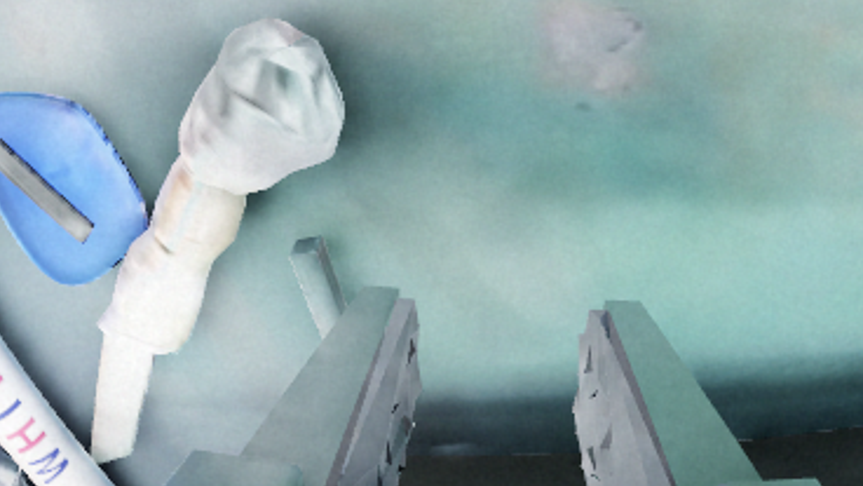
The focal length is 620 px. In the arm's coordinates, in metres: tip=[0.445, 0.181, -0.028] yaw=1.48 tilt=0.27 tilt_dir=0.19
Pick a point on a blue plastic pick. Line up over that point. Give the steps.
Blue plastic pick: at (116, 212)
Where the gripper would land: (486, 216)
Gap right in the image ≈ -0.064 m
Gap up in the image ≈ 0.002 m
Image right, in the arm's axes = (cos(yaw), sin(yaw)) = (cos(1.48), sin(1.48)) = (0.091, 0.996)
Image up, in the arm's axes = (-sin(yaw), cos(yaw)) = (-0.996, 0.091)
Move = gap right · image right + gap up · image up = -0.064 · (0.091, 0.996) + 0.002 · (-0.996, 0.091) = (-0.008, -0.064) m
Goal = tip + move = (0.445, 0.181) + (-0.008, -0.064) = (0.437, 0.117) m
Distance to move = √((-0.008)² + (-0.064)²) = 0.064 m
Lined up before moving (within 0.02 m)? 0.064 ≥ 0.02, so no
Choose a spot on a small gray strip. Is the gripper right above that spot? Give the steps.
Small gray strip: at (66, 210)
Where the gripper would land: (486, 216)
Gap right in the image ≈ -0.074 m
Gap up in the image ≈ 0.003 m
Image right, in the arm's axes = (cos(yaw), sin(yaw)) = (cos(1.48), sin(1.48)) = (0.091, 0.996)
Image up, in the arm's axes = (-sin(yaw), cos(yaw)) = (-0.996, 0.091)
Move = gap right · image right + gap up · image up = -0.074 · (0.091, 0.996) + 0.003 · (-0.996, 0.091) = (-0.010, -0.073) m
Goal = tip + move = (0.445, 0.181) + (-0.010, -0.073) = (0.435, 0.108) m
Distance to move = √((-0.010)² + (-0.073)²) = 0.074 m
Lined up (within 0.02 m)? 0.074 ≥ 0.02, so no
